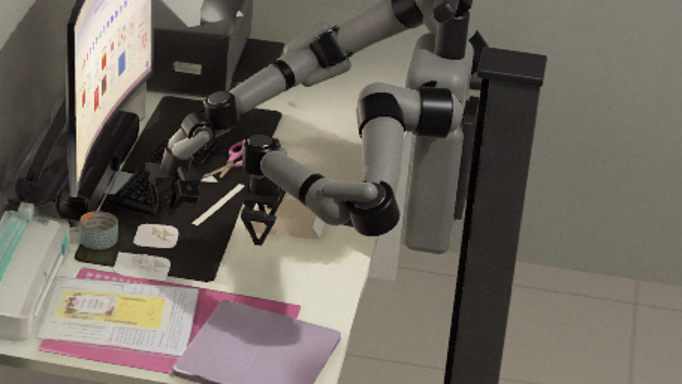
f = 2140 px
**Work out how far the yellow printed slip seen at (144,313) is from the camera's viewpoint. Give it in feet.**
13.5 ft

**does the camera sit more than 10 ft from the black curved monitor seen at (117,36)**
yes

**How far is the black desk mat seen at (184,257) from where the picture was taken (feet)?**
14.1 ft

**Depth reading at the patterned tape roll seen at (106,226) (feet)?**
14.3 ft

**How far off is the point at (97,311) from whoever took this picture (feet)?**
13.5 ft

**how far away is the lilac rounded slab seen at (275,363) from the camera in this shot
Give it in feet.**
13.1 ft

